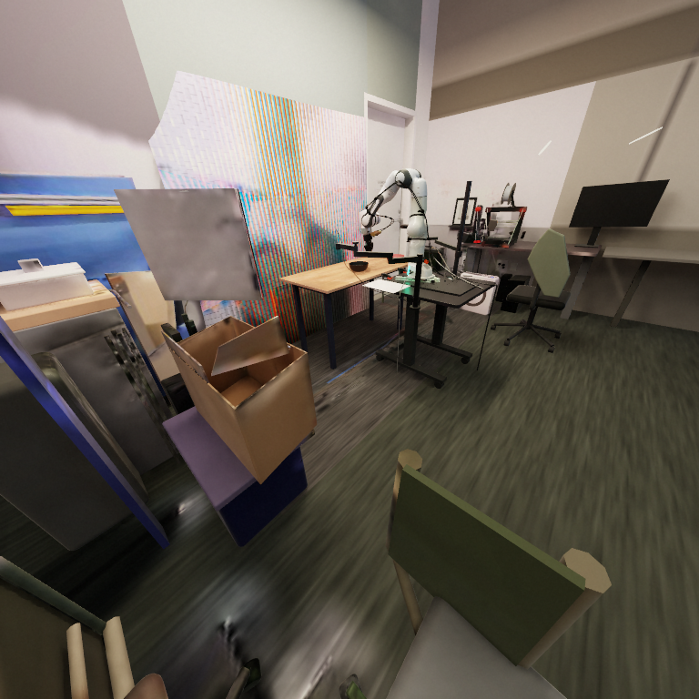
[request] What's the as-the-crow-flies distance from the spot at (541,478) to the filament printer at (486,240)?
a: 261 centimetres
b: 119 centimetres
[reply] a
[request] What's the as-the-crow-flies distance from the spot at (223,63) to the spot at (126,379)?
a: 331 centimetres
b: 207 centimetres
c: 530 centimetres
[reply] b
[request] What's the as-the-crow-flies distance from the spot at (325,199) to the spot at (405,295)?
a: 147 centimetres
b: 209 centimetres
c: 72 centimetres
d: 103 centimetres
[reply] a
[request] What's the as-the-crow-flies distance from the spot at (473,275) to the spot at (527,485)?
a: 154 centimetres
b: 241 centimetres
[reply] b
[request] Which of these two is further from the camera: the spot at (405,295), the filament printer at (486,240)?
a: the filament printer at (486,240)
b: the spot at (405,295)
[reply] a
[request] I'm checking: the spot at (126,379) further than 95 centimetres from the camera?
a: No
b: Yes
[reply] b
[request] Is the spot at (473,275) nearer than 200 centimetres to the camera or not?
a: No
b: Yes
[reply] a
